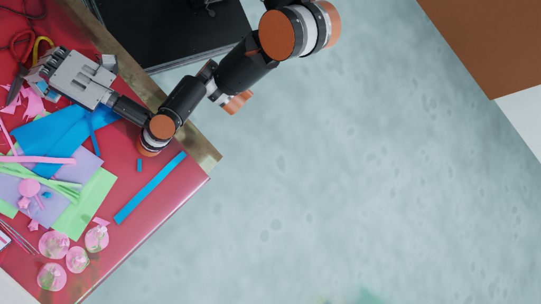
If I'm looking through this camera, how far away is the spot at (52,117)? (Unit: meters) Digits only. 1.185
How far does the camera sit from the scissors @ (18,81)? (Unit: meters) Digits only. 1.160
How far back from the lens is the spot at (165,138)? (Unit: meters) Digits only. 1.158
Estimate the distance from the camera to the green paper sheet @ (82,216). (Unit: meters) Digits only. 1.180
